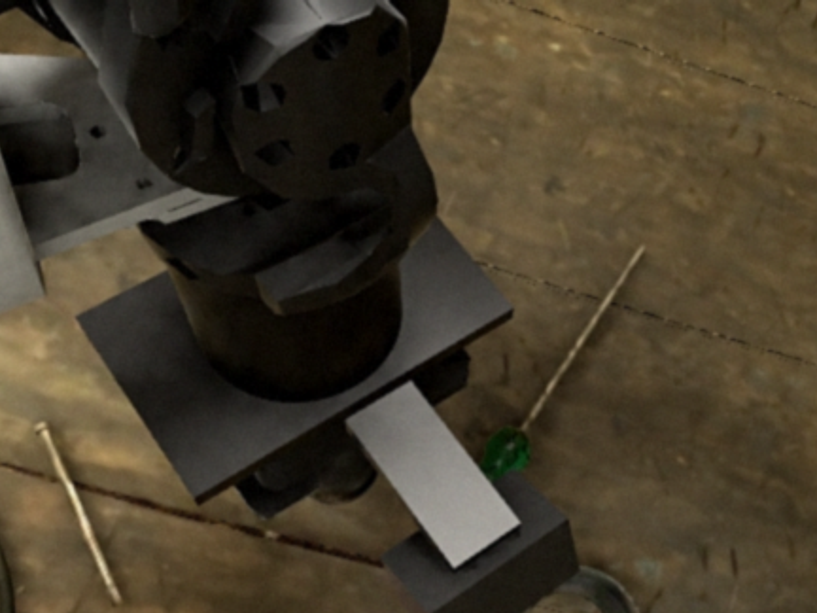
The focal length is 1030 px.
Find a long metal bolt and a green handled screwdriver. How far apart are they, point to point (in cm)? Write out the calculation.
Long metal bolt: at (80, 515), depth: about 42.5 cm
Green handled screwdriver: at (500, 455), depth: about 45.8 cm
Offset across the image: about 17.4 cm
Depth offset = 45.8 - 42.5 = 3.3 cm
Straight-line distance = sqrt(offset across the image^2 + depth offset^2) = sqrt(17.4^2 + 3.3^2) = 17.7 cm
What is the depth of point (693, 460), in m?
0.498
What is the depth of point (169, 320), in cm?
28.4
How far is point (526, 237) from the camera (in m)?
0.511
